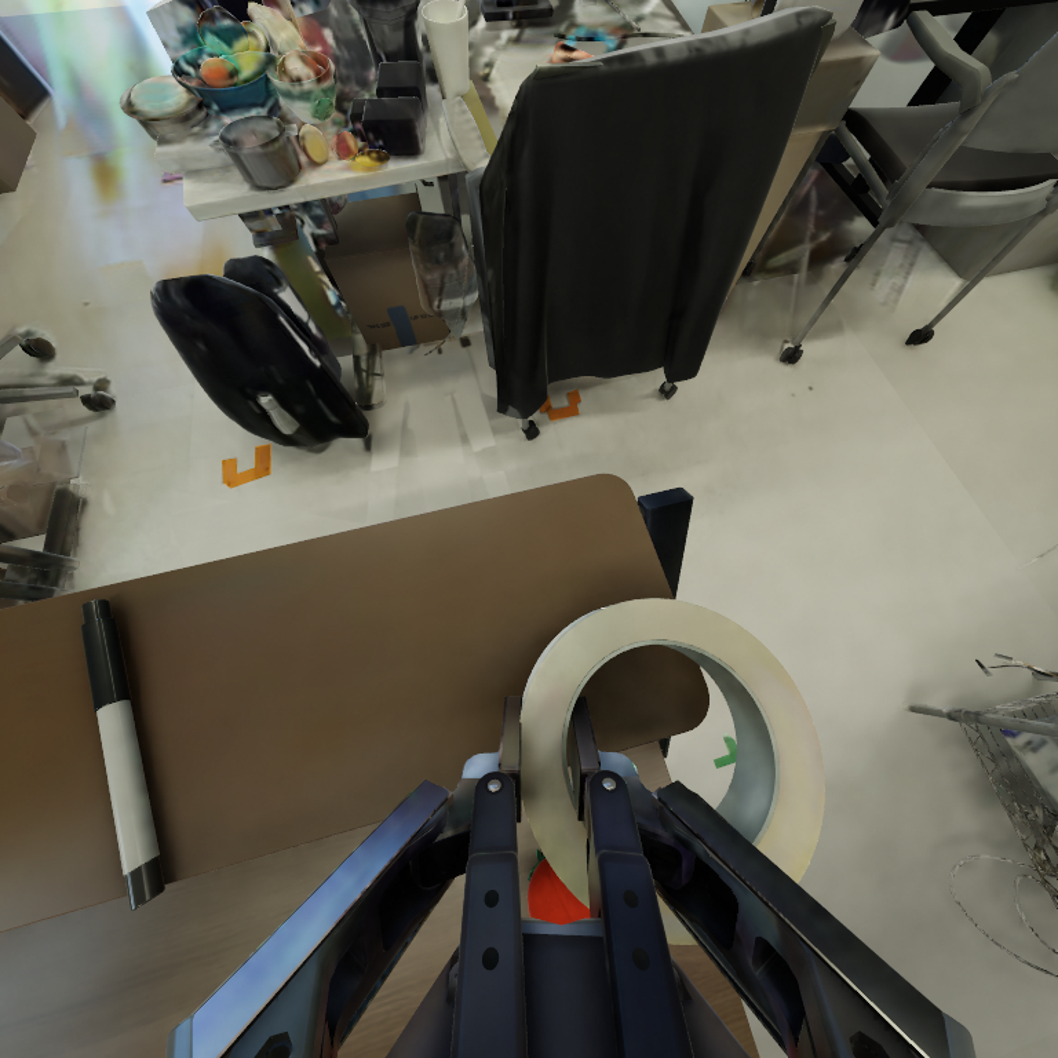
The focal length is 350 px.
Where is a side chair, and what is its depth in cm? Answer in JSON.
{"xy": [1010, 143], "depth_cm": 80.1}
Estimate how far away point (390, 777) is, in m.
0.166
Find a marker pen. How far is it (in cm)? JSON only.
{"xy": [134, 825], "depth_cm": 15.2}
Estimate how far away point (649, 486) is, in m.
1.141
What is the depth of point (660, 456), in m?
1.178
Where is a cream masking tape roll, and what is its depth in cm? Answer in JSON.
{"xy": [790, 803], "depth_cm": 12.5}
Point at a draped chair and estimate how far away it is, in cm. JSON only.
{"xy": [609, 266], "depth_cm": 67.6}
